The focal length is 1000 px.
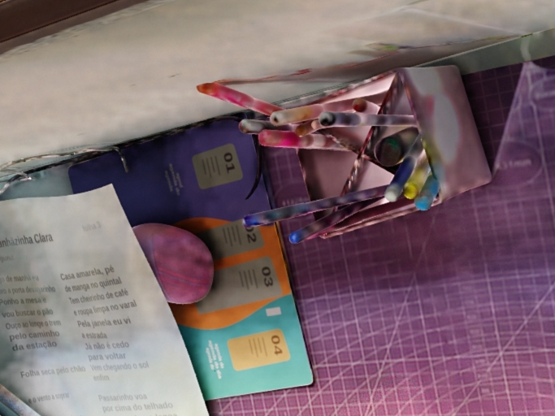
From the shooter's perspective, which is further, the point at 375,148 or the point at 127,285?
the point at 127,285

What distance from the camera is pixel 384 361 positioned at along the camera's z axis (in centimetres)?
71.0

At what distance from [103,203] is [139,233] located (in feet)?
0.134

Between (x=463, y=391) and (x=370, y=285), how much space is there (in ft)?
0.318

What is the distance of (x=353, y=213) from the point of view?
60.5 cm

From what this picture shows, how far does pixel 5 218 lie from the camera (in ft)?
2.783

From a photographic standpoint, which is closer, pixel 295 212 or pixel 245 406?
pixel 295 212

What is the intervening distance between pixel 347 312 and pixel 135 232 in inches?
6.95

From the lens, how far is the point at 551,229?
2.101ft

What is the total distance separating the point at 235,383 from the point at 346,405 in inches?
3.64

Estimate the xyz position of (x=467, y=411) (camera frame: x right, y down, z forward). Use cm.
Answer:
(13.0, 14.0, 68.5)

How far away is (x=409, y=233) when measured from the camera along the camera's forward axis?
688mm

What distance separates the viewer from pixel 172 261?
0.748m

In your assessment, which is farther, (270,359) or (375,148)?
(270,359)

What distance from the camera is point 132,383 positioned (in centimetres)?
79.5

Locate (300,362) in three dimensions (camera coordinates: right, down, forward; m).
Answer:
(0.017, 0.114, 0.739)

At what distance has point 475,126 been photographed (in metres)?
0.652
